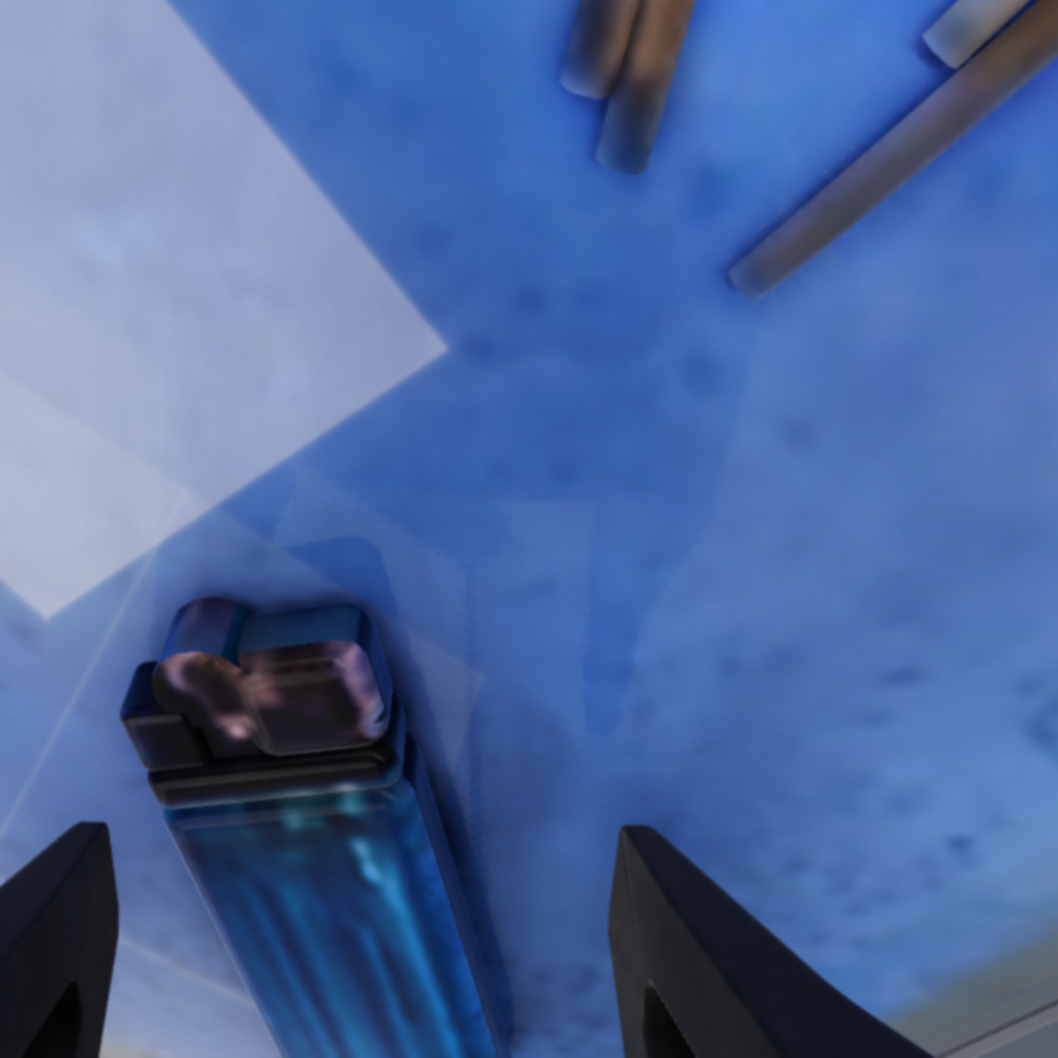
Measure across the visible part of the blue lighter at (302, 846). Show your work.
True size ≈ 2.8 cm
Edge pixels: (196, 885), (434, 798)
Apparent size = √((434 − 196)² + (885 − 798)²) = 253 px
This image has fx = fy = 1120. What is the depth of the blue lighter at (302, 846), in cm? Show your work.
Distance = focal length × true size / apparent size = 1120 × 2.8 / 253 = 12.4 cm
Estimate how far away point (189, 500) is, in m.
0.107
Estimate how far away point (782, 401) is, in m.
0.096
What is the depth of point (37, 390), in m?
0.101
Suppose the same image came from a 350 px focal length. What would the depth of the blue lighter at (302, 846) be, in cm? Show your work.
Distance = focal length × true size / apparent size = 350 × 2.8 / 253 = 3.9 cm
